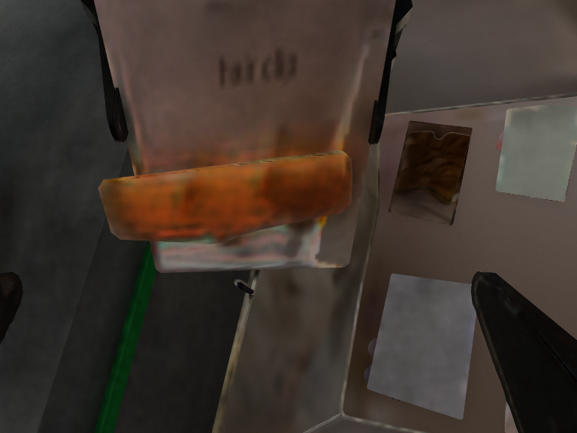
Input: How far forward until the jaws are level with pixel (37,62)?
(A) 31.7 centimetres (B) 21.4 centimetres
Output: B
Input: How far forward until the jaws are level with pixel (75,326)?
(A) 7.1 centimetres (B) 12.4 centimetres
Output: A
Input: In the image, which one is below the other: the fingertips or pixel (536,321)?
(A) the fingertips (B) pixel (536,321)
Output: B
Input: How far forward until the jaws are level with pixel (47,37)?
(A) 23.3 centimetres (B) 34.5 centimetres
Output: A
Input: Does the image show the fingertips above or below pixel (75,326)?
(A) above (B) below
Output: A
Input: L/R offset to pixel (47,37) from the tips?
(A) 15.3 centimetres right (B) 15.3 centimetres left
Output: B
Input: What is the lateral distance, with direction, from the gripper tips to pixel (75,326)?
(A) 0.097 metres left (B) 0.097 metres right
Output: A
